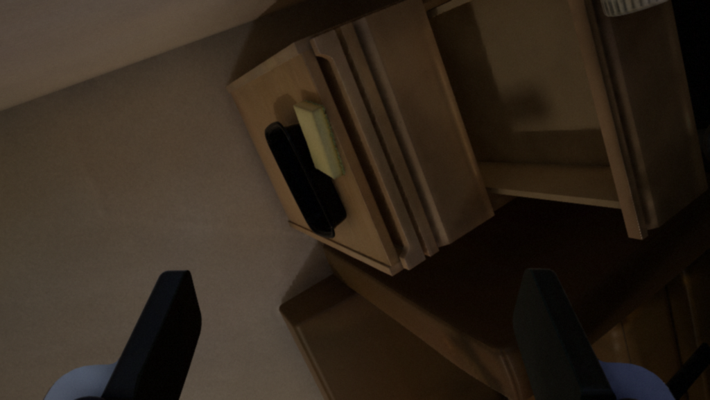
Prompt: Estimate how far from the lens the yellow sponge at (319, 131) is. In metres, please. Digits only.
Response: 0.704

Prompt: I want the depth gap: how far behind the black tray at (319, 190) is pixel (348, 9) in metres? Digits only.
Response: 0.459

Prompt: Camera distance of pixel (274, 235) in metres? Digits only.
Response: 1.265

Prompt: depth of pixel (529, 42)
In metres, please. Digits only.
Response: 0.762

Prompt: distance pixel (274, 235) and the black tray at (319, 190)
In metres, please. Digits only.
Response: 0.498

